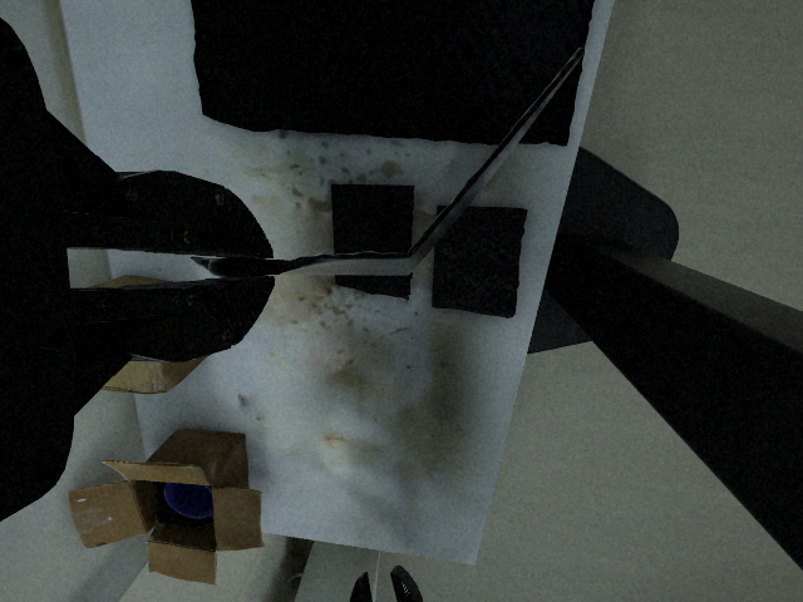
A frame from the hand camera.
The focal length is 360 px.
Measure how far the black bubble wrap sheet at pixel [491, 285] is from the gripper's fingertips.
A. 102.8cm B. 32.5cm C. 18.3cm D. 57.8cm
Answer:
B
